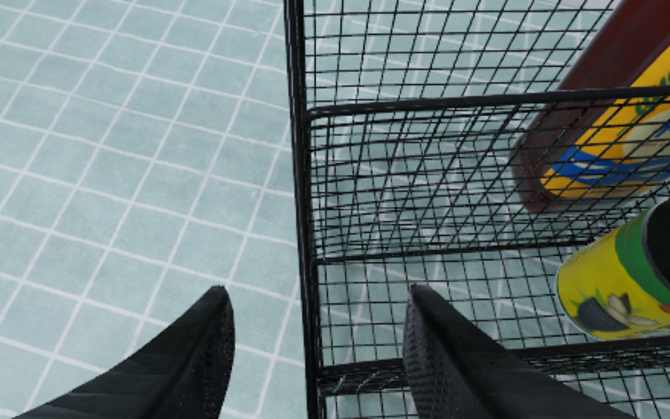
Estimate depth: the black wire rack near x=293, y=51.
13.6cm

Looking at this photo, what's the depth of the spot at pixel x=144, y=384?
7.2cm

How far does the camera sit from the spot at pixel x=83, y=165?
34.5cm

